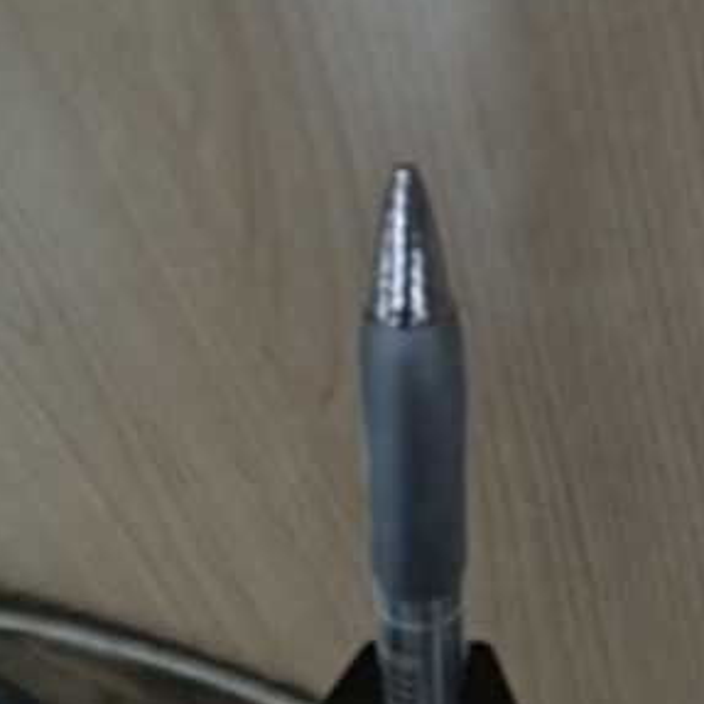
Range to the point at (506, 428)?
176 millimeters.
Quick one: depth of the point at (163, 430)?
202 millimeters.
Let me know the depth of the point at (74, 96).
162 millimeters.
